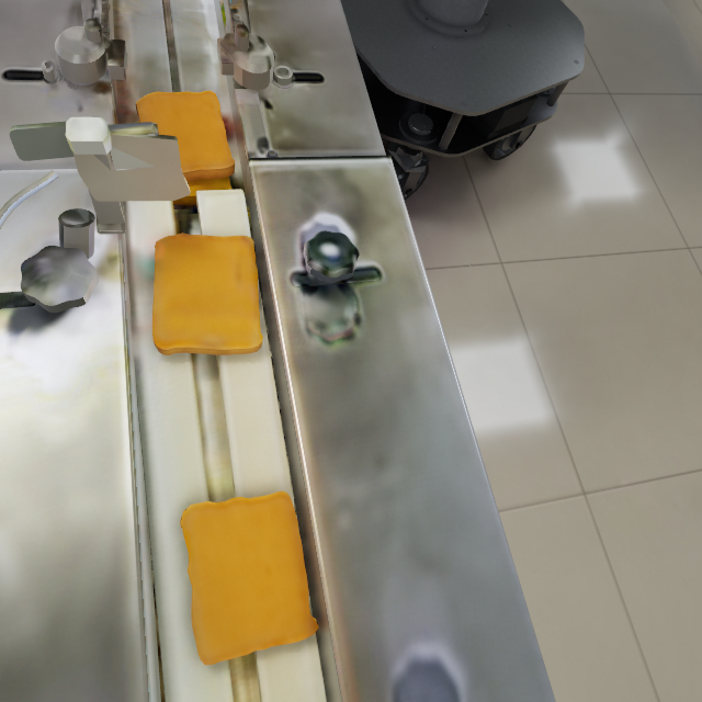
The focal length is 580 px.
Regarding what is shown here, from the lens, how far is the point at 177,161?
35.4cm

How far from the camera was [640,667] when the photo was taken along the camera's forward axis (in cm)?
115.4

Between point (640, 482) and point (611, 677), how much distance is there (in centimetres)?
41.9

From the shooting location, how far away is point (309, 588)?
14.57 inches

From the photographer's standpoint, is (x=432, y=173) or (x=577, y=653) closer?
(x=577, y=653)

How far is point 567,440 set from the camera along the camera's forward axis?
1.335m

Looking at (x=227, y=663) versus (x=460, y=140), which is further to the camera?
(x=460, y=140)

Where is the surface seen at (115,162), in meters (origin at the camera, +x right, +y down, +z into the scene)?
(-0.141, -0.113, 0.346)

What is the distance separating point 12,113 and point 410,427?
1.248 ft

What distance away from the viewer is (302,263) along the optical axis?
412mm

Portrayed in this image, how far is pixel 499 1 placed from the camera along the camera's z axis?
1354 mm

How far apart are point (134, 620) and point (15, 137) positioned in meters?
0.269

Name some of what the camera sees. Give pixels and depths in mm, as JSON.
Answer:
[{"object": "dark knob", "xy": [330, 260], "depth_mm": 383}, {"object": "toast slice", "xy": [269, 589], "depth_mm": 342}, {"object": "metal guide bracket", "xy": [109, 177], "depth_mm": 356}]

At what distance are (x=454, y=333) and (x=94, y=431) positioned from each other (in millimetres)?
1136

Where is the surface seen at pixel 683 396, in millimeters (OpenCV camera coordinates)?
(836, 114, 1451)

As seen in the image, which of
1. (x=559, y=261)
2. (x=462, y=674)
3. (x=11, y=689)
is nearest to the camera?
(x=11, y=689)

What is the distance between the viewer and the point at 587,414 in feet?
4.512

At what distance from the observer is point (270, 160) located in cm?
44.6
